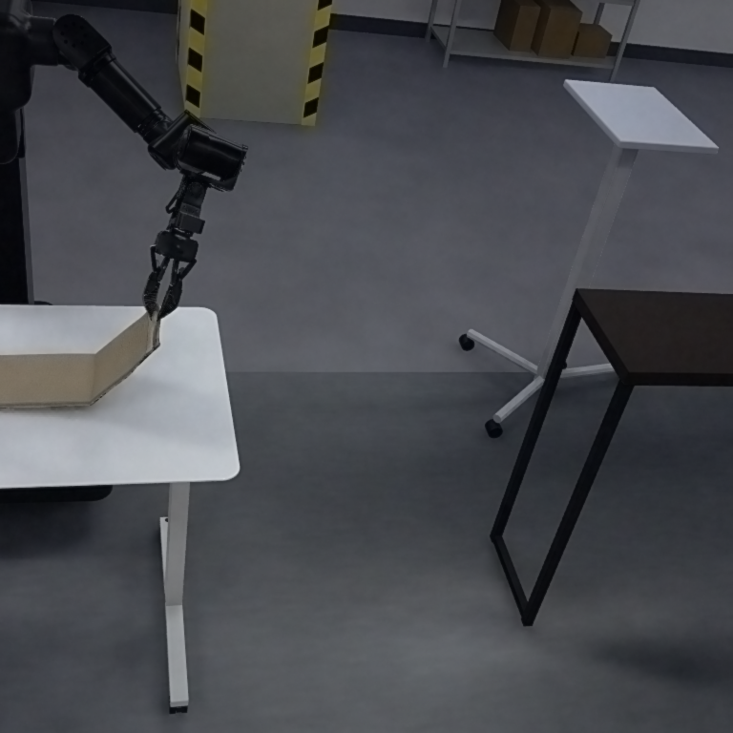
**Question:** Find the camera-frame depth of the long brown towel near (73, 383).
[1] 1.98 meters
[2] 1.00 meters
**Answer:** [1] 1.98 meters

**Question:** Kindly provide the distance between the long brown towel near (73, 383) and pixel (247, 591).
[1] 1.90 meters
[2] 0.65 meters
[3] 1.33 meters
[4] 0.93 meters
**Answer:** [4] 0.93 meters

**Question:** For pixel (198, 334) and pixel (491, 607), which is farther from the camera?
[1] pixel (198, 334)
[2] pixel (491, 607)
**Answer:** [2] pixel (491, 607)

